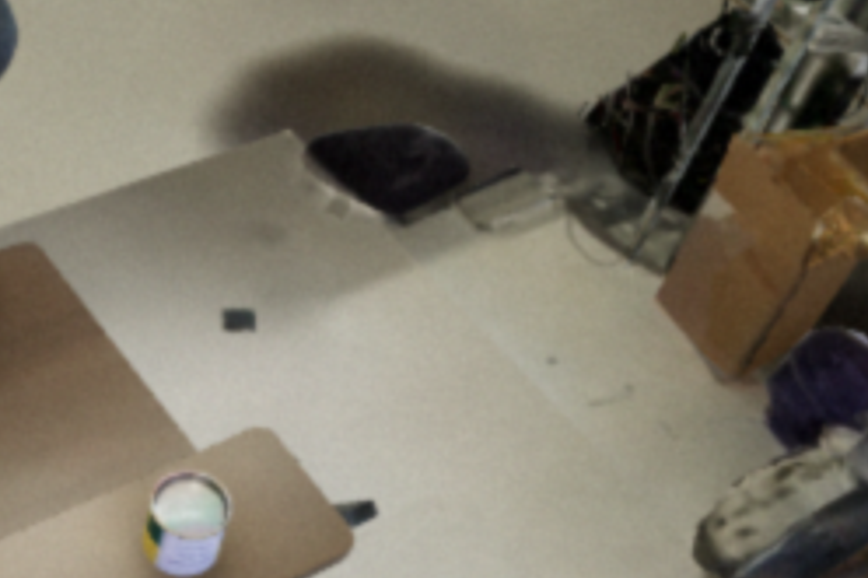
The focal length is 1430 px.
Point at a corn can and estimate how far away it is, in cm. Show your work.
Position in the image: (194, 513)
Edges: (177, 574), (197, 473)
Size in the image = sqrt((197 - 177)^2 + (574 - 473)^2) = 103 px
Actual size: about 8.2 cm
Depth = focal length * actual size / size in the image = 1430 * 8.2 / 103 = 113.8 cm
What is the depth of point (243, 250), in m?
2.619
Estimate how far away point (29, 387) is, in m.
1.417
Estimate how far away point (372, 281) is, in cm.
263.5
